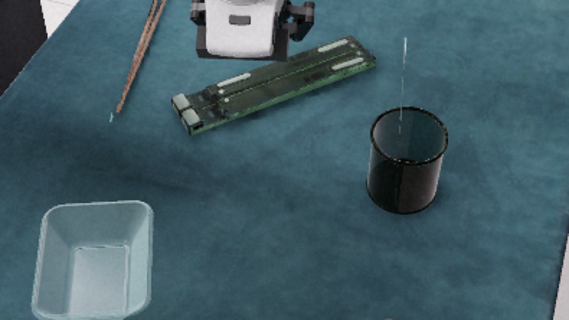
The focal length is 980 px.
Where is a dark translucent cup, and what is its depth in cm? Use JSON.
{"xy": [421, 153], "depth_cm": 118.5}
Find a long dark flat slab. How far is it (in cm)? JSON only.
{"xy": [225, 100], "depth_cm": 123.0}
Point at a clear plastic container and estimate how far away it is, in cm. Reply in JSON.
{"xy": [95, 248], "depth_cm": 107.6}
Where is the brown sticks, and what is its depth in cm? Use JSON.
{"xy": [144, 36], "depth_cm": 131.5}
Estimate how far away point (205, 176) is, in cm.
116.2
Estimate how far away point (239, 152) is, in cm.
119.3
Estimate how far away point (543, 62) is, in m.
1.351
